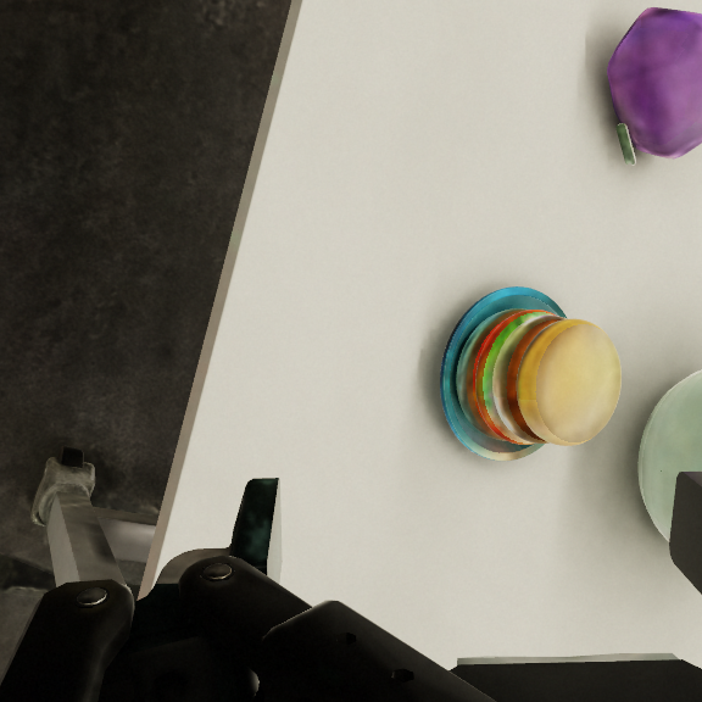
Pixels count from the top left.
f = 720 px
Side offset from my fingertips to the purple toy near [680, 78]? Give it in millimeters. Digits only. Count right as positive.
+163

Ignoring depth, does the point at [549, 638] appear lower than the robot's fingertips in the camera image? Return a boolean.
True

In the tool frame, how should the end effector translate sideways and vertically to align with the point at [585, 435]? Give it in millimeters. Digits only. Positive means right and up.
+95, -52

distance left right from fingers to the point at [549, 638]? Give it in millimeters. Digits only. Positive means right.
+103

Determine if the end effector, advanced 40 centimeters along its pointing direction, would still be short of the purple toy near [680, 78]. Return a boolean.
False

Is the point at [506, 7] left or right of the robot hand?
right

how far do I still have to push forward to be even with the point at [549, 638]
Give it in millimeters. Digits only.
233

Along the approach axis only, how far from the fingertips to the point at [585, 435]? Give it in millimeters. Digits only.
180

